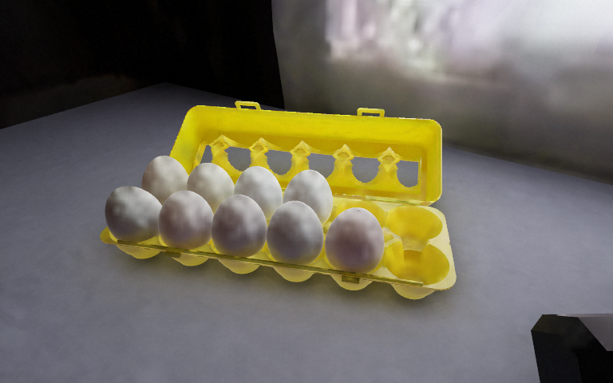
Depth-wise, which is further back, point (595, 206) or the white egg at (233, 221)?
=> Point (595, 206)
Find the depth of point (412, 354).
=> 21.9 cm
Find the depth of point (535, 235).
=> 30.9 cm
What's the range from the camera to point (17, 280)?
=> 27.7 cm
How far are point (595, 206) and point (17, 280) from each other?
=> 50.9 cm
